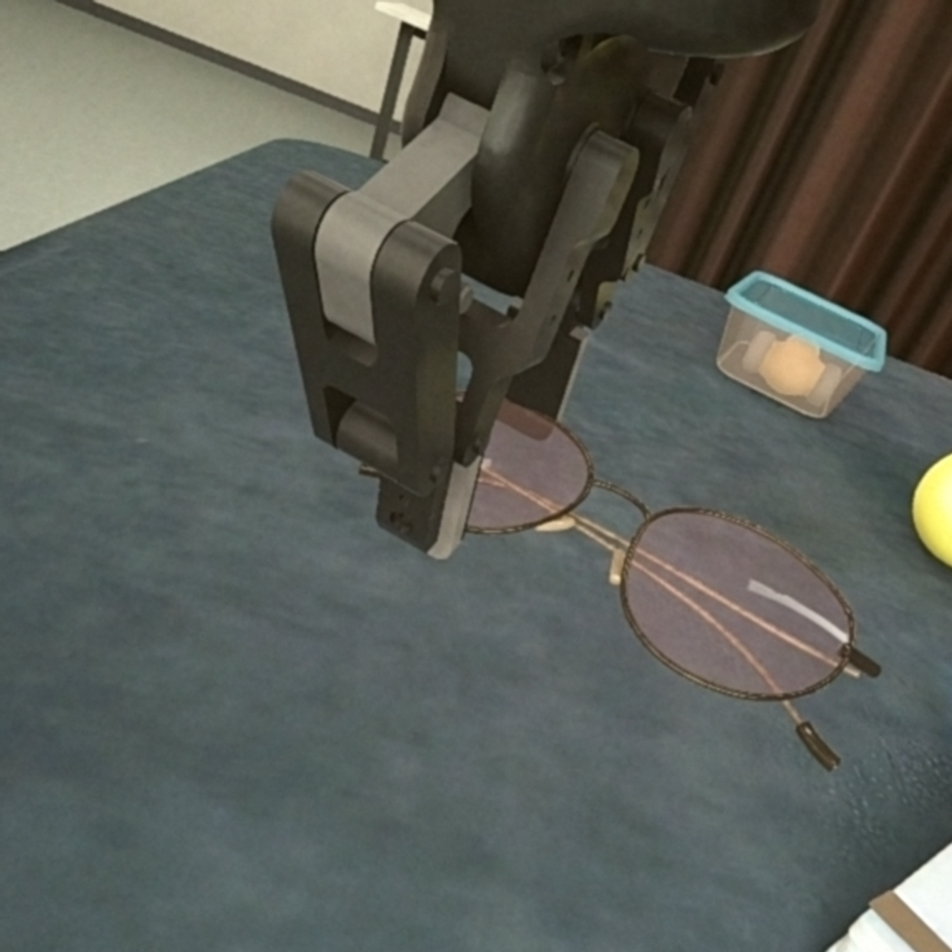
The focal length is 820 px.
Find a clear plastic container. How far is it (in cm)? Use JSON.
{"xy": [786, 362], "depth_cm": 60.3}
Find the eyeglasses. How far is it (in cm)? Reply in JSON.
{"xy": [752, 647], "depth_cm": 20.1}
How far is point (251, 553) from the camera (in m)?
0.268
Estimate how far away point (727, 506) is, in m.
0.432
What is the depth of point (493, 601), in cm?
29.3
